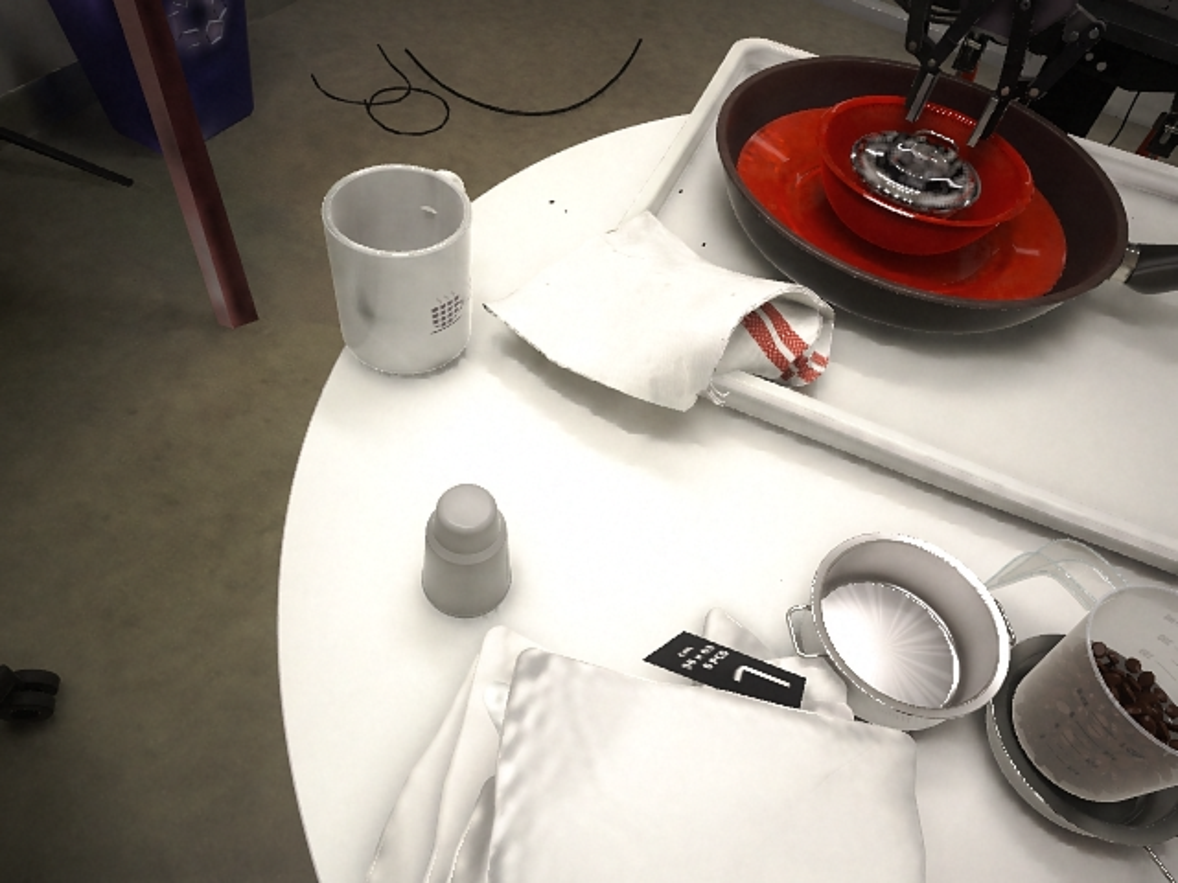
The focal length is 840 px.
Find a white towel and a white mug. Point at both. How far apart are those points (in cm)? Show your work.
White towel: at (619, 321), depth ≈ 51.2 cm
White mug: at (372, 229), depth ≈ 51.9 cm
Difference in the image plane ≈ 16.3 cm
Depth difference = 51.9 - 51.2 = 0.7 cm
Straight-line distance = √(difference in the image plane² + depth difference²) = √(16.3² + 0.7²) = 16.3 cm
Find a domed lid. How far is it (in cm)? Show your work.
Location: (937, 181)
Opposite edges: (852, 149), (977, 191)
Span in the image = √((977 - 852)² + (191 - 149)²) = 132 px
Physical span ≈ 9.6 cm
Distance = focal length × physical span / span in the image = 840 × 9.6 / 132 = 61.1 cm
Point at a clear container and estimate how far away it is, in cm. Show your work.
Location: (1050, 723)
Opposite edges: (1069, 539), (1125, 798)
Span in the image = √((1125 - 1069)² + (798 - 539)²) = 265 px
Physical span ≈ 11.8 cm
Distance = focal length × physical span / span in the image = 840 × 11.8 / 265 = 37.4 cm
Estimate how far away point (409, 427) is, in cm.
50.1
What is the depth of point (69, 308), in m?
1.469
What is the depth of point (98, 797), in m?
1.005
